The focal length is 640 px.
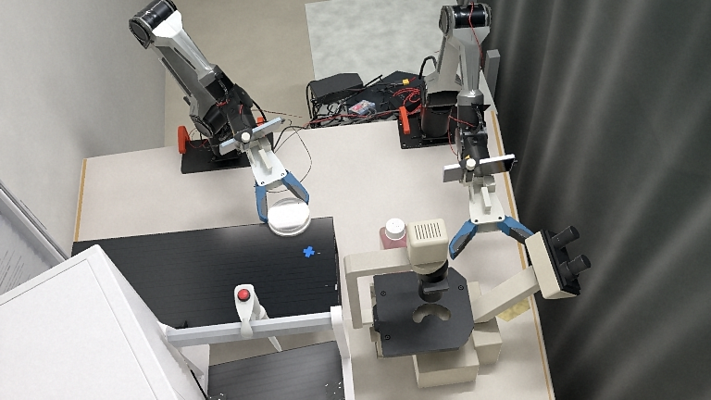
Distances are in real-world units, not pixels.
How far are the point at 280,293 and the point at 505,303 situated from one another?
0.44 meters

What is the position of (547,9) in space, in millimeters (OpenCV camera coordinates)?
(473, -468, 1586)

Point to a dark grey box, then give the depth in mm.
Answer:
(347, 80), 1894 mm

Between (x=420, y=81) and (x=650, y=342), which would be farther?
(x=420, y=81)

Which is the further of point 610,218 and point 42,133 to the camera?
point 42,133

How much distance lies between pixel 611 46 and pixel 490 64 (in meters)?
0.88

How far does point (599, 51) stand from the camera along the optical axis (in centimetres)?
124.1

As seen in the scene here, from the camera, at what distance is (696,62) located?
863mm

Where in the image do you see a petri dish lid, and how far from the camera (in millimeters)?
[293,220], 1375 millimeters

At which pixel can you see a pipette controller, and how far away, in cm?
(249, 310), 98.3 cm

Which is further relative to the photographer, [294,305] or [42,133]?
[42,133]

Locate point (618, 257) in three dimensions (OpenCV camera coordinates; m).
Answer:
(0.483, 0.106, 1.183)

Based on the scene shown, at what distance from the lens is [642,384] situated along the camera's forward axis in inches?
41.73

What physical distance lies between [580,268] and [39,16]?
1.42 m

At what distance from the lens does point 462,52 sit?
1.35m

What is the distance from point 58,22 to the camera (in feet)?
5.76

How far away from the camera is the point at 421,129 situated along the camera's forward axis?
1718 millimetres

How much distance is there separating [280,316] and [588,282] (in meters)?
0.67

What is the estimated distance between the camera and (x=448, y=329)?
1212mm

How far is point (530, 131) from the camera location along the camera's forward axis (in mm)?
1862
